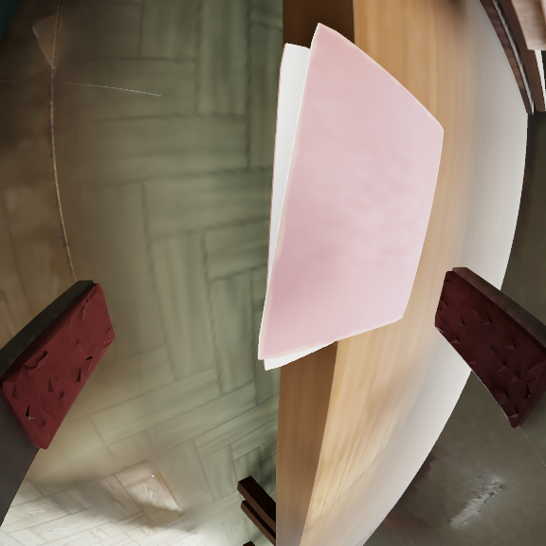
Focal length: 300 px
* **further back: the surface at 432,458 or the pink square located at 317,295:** The surface at 432,458.
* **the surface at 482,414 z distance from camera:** 50.3 cm.
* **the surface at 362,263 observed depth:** 10.3 cm.
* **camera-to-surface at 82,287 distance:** 6.4 cm.
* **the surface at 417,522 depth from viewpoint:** 69.3 cm.
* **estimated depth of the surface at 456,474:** 56.8 cm.
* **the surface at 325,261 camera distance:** 8.9 cm.
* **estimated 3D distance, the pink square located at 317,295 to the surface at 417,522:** 113.4 cm.
